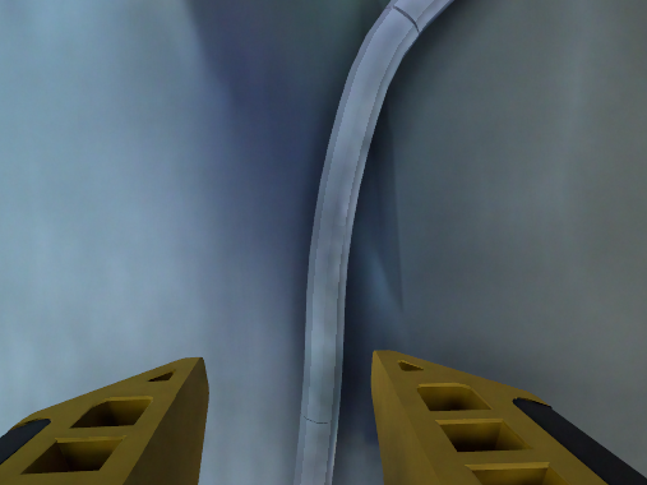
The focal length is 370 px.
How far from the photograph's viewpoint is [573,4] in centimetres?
10.8

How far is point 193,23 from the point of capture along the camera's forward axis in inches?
4.86

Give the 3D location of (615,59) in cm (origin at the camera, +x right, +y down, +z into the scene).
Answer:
(8.2, -5.1, 10.7)

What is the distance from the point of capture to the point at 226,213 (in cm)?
12.4

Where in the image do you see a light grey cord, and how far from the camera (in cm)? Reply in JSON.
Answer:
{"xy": [310, 480], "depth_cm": 11.1}

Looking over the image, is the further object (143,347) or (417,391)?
(143,347)

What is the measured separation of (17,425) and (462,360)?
110mm

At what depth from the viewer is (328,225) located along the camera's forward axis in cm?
10.7

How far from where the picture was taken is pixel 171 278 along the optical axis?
0.127 metres

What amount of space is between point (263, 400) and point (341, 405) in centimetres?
2.7

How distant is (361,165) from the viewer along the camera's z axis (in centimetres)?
10.7

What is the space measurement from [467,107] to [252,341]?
101 millimetres

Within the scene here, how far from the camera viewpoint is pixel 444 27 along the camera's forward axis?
0.113m

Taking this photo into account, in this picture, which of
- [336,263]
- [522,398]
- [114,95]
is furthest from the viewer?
[114,95]

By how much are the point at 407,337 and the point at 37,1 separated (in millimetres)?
180

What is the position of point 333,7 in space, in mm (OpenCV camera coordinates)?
(3, -75, 117)

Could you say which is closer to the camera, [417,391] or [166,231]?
[417,391]

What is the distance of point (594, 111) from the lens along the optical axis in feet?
0.356
